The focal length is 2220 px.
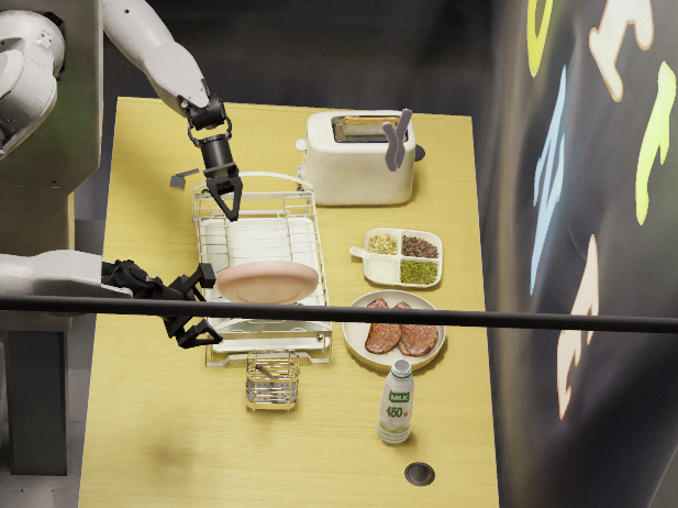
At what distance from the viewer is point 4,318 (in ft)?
14.571

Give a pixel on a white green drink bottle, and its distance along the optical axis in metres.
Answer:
(393, 424), 4.284 metres

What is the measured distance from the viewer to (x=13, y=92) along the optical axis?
3.773m

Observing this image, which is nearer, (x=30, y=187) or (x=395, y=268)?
(x=30, y=187)

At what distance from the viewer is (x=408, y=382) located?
4.218m

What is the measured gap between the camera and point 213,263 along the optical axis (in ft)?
15.154

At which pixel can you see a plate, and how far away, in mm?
[357,343], 4501 mm

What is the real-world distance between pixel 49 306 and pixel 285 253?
1818mm

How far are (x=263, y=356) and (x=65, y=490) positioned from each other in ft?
2.151

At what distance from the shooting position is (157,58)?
439.6cm

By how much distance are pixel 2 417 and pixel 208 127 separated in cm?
95.5

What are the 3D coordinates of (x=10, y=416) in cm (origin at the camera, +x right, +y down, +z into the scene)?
(-69.7, 34.4, 469.5)

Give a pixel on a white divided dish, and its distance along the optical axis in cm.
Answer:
(385, 266), 466.1 cm

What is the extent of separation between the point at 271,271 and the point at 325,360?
245 mm

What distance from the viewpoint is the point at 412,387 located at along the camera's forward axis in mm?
4242

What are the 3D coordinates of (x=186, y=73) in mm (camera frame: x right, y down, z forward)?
(-301, -357, 4370)

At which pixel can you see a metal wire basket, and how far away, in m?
(257,393), 4.376 m

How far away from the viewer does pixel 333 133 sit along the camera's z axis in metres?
4.707

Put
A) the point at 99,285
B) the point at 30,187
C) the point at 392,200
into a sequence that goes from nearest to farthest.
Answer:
the point at 99,285 < the point at 30,187 < the point at 392,200

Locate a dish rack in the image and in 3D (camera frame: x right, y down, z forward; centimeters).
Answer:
(255, 196), at (-17.6, -12.2, 467.9)

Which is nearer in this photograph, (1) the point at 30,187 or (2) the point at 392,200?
(1) the point at 30,187

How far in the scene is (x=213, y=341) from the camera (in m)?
4.065
